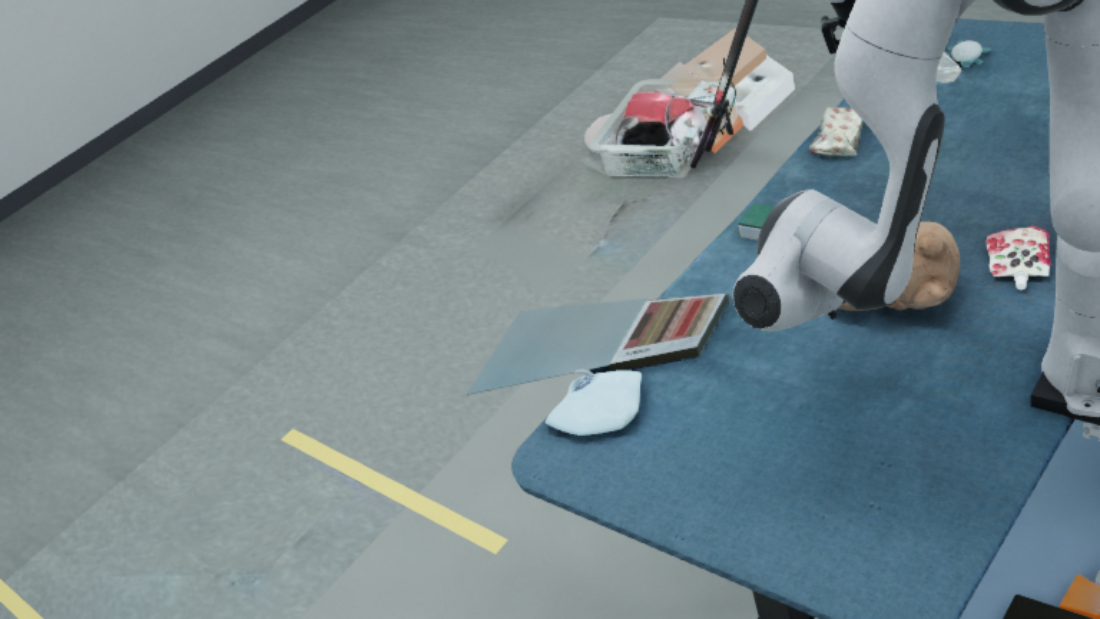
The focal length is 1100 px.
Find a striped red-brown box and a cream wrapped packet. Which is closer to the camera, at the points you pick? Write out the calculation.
Striped red-brown box: pixel (603, 324), depth ≈ 188.5 cm
Cream wrapped packet: pixel (835, 126), depth ≈ 217.4 cm
Compare the depths: 188.5 < 217.4
Closer to the camera: striped red-brown box
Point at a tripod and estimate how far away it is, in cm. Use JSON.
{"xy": [718, 113], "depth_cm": 338.1}
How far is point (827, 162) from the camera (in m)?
2.126
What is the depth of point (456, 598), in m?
2.496
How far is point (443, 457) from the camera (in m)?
2.872
